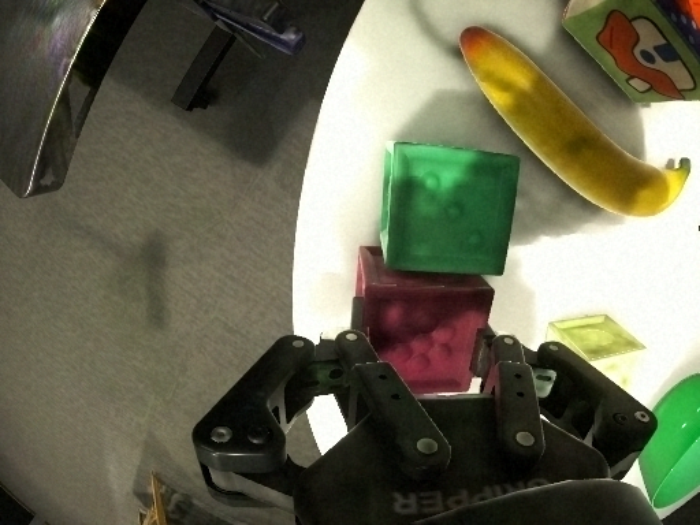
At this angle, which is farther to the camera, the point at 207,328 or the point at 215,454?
the point at 207,328

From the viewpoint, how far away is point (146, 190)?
93.9 centimetres

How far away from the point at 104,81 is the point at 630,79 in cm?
128.8

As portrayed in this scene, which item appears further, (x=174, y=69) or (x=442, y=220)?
(x=174, y=69)

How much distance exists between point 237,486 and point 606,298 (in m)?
0.254

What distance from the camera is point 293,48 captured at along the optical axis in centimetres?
20.4

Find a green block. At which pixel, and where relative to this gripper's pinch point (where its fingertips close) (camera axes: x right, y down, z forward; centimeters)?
[446, 224], offset (1.0, -4.2, -2.9)

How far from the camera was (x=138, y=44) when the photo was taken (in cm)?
79.3

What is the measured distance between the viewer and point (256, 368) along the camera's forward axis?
0.100 metres

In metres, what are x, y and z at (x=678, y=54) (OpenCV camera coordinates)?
(0.158, -0.100, 0.089)

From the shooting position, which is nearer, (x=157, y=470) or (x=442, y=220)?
(x=442, y=220)

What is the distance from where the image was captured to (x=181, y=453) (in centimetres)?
130.0

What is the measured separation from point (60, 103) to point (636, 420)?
0.319 m

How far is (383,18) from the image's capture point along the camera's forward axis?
0.518 feet

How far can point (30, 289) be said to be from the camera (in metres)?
1.082

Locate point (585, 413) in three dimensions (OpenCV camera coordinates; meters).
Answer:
(0.090, 0.057, 0.102)

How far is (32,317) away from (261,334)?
3.993ft

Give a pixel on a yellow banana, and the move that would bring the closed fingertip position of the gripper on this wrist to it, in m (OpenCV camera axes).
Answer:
(543, 111), offset (0.063, -0.099, -0.032)

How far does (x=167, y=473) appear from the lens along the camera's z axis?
4.495ft
